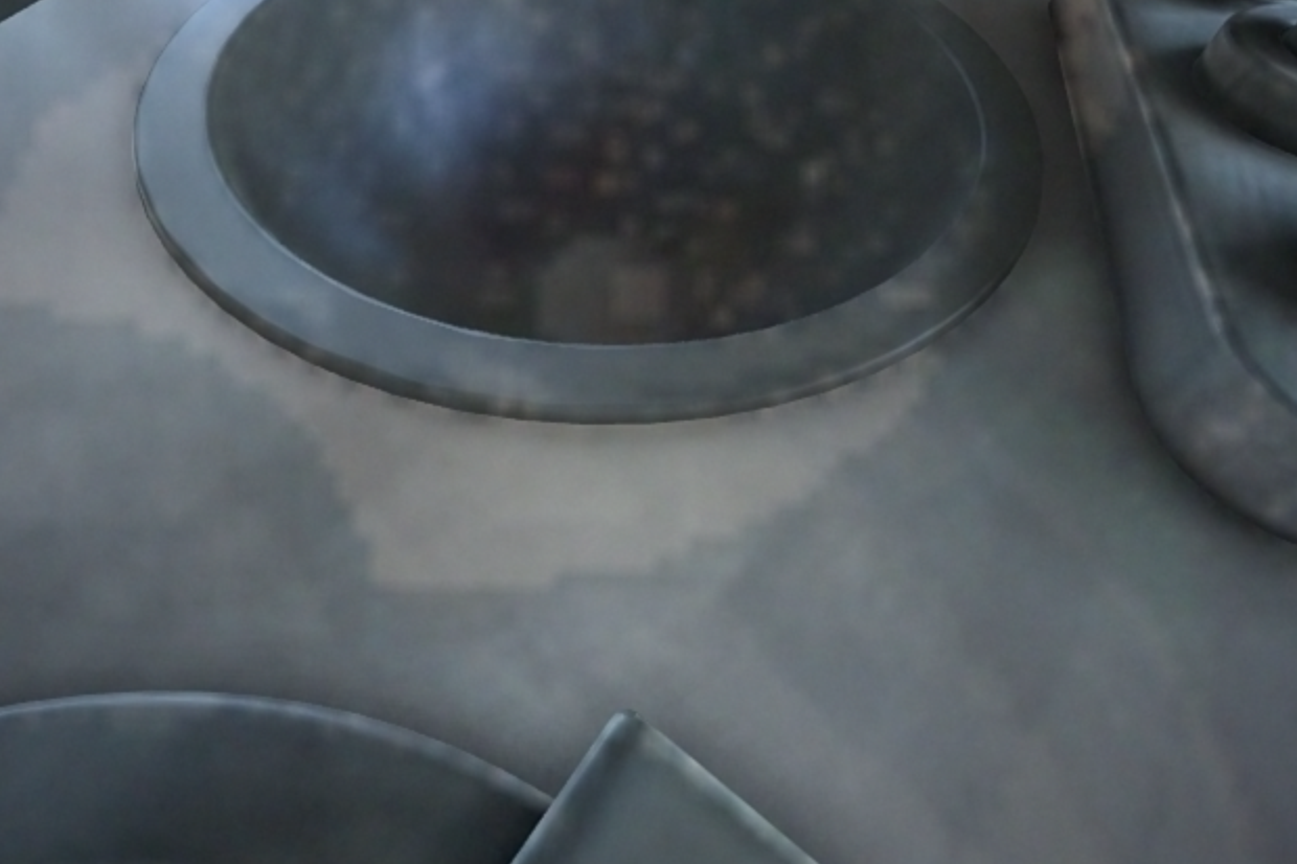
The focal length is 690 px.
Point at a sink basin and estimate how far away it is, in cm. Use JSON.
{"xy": [695, 109], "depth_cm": 20.2}
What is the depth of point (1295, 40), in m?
0.111
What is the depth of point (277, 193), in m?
0.133
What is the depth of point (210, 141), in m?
0.110
